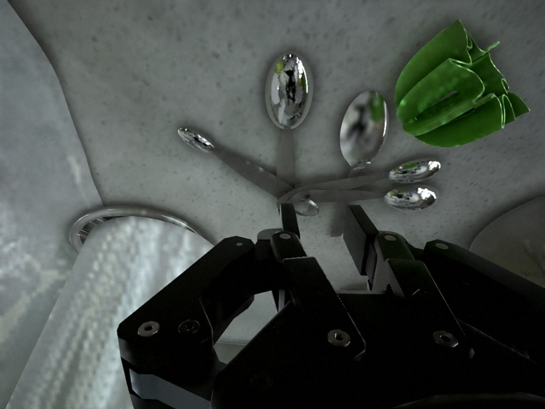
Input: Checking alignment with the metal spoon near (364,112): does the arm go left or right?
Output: right
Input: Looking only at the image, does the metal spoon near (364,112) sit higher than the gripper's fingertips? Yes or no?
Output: yes
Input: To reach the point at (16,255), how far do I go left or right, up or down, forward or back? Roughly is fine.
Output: 26 centimetres left, then 8 centimetres down, then 10 centimetres forward
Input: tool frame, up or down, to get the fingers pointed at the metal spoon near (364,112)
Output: up
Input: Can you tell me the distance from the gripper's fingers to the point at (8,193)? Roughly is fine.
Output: 25 centimetres
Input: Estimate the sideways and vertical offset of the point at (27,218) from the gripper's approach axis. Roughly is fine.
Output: 24 centimetres left, then 4 centimetres down
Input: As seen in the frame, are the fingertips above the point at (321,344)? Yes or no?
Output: yes
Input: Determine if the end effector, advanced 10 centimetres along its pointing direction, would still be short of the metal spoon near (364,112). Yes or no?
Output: no
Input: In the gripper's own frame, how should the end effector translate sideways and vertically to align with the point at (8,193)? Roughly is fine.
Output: 23 centimetres left, then 1 centimetre down
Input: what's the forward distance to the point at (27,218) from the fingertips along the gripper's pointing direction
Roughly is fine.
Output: 10 centimetres
